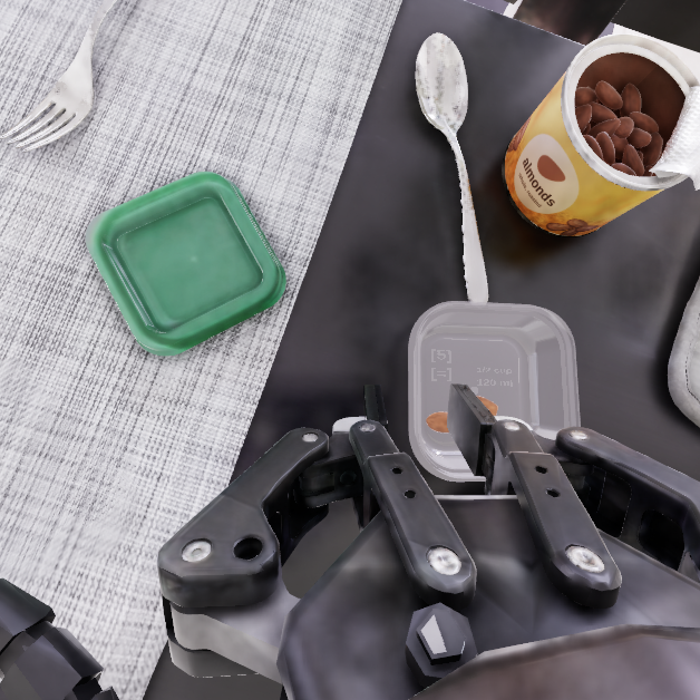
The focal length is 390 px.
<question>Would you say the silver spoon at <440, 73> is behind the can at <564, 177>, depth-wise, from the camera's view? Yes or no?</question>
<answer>Yes</answer>
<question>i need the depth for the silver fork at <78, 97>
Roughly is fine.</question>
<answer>22 cm</answer>
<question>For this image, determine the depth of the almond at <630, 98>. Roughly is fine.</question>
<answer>23 cm</answer>
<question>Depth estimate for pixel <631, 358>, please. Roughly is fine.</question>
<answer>25 cm</answer>
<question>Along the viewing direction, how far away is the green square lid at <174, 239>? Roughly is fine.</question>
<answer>22 cm</answer>
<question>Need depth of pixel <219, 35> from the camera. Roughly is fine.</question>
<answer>24 cm</answer>
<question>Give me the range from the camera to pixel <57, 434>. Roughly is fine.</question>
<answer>20 cm</answer>
